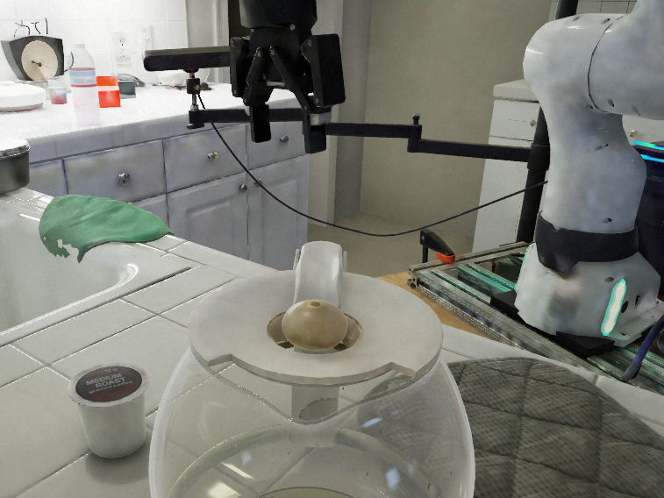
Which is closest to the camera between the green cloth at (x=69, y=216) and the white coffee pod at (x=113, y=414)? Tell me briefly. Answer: The white coffee pod.
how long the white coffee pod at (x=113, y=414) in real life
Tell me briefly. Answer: 6.0 centimetres end to end.
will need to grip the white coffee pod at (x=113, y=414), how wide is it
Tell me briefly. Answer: Probably around 4.0 centimetres.
